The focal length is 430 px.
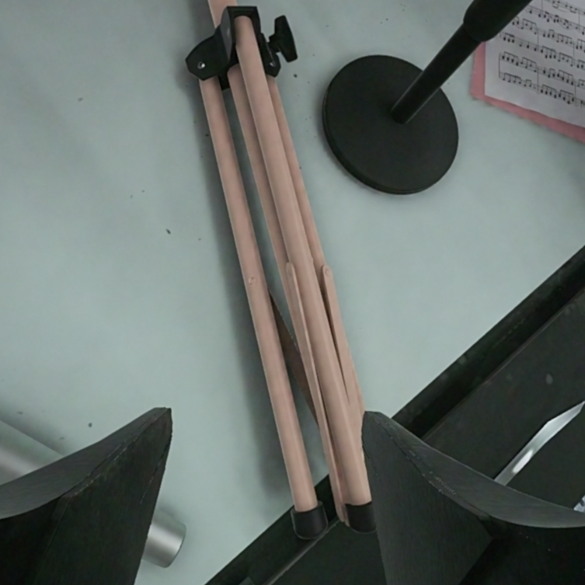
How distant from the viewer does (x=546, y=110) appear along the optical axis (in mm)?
400

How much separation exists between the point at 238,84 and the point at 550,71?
0.317 meters

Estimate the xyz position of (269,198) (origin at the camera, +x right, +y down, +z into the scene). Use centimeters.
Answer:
(-1.4, -5.9, 26.9)

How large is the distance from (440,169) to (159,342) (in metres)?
0.250

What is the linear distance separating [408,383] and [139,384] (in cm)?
18.6

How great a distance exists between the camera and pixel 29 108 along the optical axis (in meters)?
0.278

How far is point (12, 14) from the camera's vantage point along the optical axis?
0.286 m

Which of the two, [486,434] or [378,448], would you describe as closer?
[378,448]

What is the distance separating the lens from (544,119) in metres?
0.398

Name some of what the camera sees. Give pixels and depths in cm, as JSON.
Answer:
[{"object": "pink folding music stand", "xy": [322, 354], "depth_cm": 24.2}, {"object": "pink page", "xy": [566, 127], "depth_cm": 40.4}, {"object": "black microphone stand", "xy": [396, 109], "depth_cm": 32.2}]

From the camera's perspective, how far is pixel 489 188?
1.207 ft

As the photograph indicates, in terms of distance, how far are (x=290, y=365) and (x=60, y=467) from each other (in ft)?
0.623

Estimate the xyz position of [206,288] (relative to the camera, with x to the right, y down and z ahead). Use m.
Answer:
(-0.058, -0.003, 0.287)

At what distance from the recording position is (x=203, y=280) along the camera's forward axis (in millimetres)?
288

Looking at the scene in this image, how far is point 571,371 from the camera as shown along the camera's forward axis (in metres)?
0.349

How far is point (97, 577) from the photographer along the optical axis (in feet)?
0.287

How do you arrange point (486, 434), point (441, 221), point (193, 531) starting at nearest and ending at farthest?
point (193, 531) → point (486, 434) → point (441, 221)

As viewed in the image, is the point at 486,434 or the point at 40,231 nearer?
the point at 40,231
